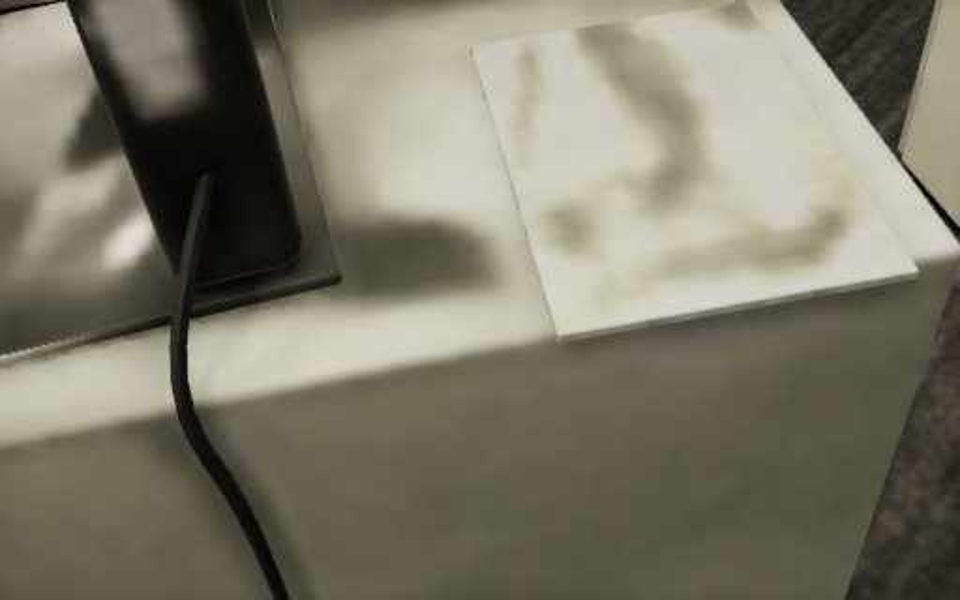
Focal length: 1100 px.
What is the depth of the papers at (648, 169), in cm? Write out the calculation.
Physical span ≈ 9.9 cm
Edges: (514, 194), (832, 137)
Span in the image = √((832 - 514)² + (194 - 137)²) = 323 px
Distance from the camera = focal length × physical span / span in the image = 1100 × 9.9 / 323 = 33.7 cm
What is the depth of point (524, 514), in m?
0.36
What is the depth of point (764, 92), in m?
0.35
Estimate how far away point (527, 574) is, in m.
0.39
